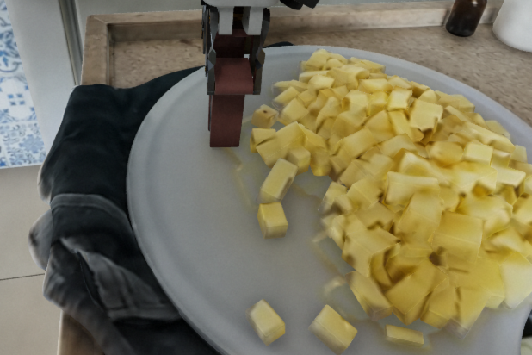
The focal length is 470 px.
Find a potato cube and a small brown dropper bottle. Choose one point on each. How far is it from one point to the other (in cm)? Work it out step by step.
Potato cube: pixel (265, 322), depth ≈ 23.6 cm
Small brown dropper bottle: pixel (460, 14), depth ≈ 49.5 cm
Gap across the image ≈ 31.2 cm
Depth gap = 49.5 − 23.6 = 25.9 cm
Straight-line distance = √(gap across the image² + depth gap²) = √(31.2² + 25.9²) = 40.5 cm
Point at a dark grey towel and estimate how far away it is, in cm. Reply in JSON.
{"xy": [81, 235], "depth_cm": 25.6}
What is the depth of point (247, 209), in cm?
30.1
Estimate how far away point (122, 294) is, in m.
0.243
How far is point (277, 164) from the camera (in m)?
0.312
